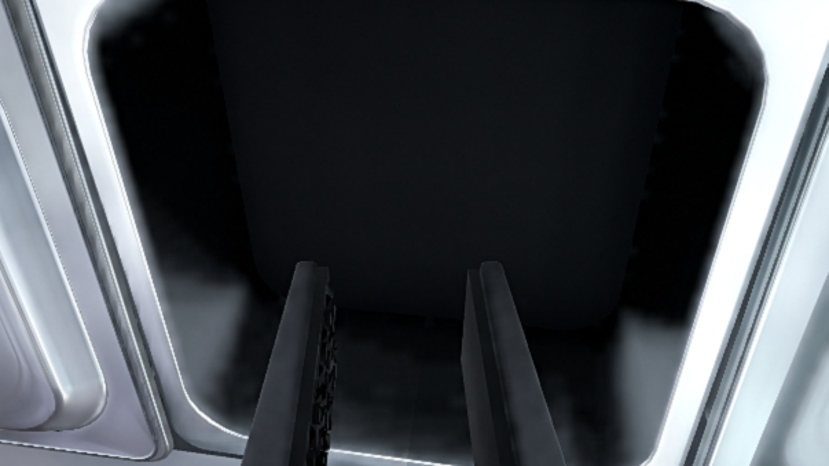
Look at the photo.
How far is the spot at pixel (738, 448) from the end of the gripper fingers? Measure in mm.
107 mm

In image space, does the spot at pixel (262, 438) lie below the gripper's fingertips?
Yes

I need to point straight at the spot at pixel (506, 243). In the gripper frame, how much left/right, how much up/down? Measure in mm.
Right: 40 mm; down: 50 mm

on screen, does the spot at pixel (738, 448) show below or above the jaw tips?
Below

